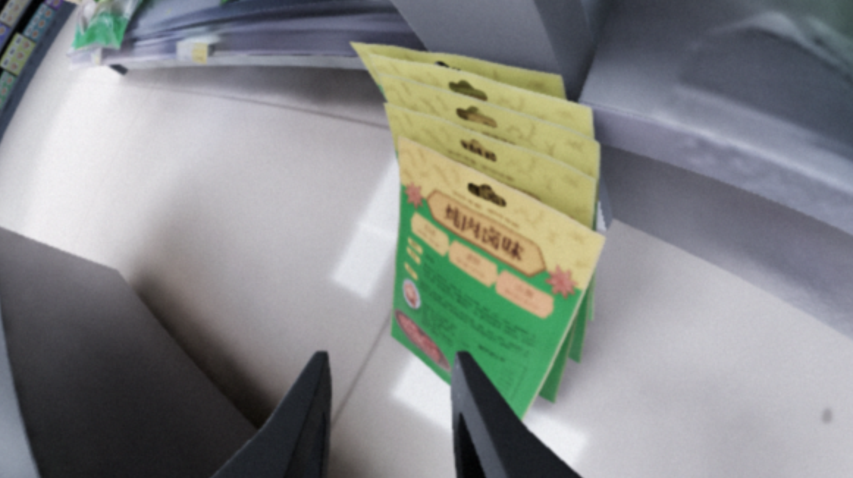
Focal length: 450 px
Question: Looking at this frame, should the TCP go left to align with the spice packet @ 532,104?
Answer: no

Question: What lateral offset separates pixel 129,412 from the gripper's fingertips? Answer in a sentence.
Answer: The left/right displacement of pixel 129,412 relative to the tool tip is 18.1 centimetres left.

Question: What's the left-right separation from the fingertips to pixel 188,392? Answer in a sentence.
Answer: The left/right displacement of pixel 188,392 relative to the tool tip is 17.4 centimetres left.

Question: What left-right shift would put the TCP in line with pixel 394,84? Answer in a sentence.
Answer: For the fingers to line up with pixel 394,84, the hand should shift 0.4 centimetres right.

Question: how far is pixel 188,392 in front of gripper along the direction its pointing
Answer in a sentence.
Answer: In the gripper's forward direction, the gap from the tips to pixel 188,392 measures 14.9 centimetres.

